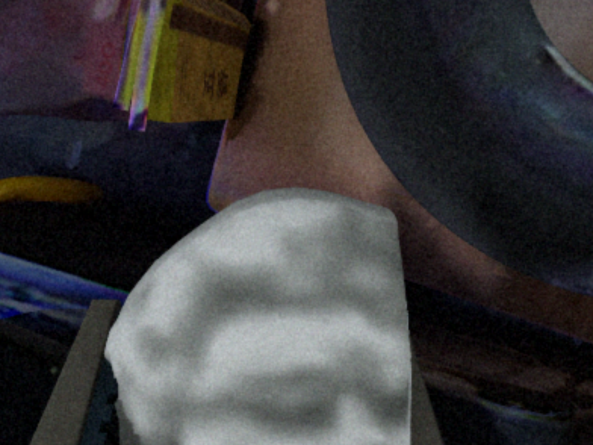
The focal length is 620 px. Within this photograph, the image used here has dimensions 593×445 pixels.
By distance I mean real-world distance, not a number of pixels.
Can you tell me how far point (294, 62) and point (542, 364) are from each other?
0.650 ft

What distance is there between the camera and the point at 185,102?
0.277m

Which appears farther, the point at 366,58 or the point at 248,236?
the point at 366,58

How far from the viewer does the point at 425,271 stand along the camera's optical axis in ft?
1.089

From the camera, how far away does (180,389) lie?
0.081m

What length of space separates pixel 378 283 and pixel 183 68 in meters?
0.208

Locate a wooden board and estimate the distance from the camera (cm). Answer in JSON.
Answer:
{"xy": [301, 141], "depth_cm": 33.6}

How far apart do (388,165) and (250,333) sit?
25.8 cm

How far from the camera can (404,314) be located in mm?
78

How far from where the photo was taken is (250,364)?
0.077 m

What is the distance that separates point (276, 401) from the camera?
0.079m

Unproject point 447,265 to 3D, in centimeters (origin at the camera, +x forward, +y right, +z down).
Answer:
(32.9, 7.8, 2.2)

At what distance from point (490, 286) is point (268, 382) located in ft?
0.882

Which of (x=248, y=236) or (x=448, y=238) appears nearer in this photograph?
(x=248, y=236)

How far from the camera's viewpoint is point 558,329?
321mm

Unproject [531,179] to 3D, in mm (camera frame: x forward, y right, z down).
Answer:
(281, 105, -19)

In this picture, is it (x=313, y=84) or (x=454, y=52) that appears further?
(x=313, y=84)

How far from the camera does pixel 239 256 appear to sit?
0.079 metres

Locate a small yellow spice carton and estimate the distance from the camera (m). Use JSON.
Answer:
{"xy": [191, 52], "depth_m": 0.270}
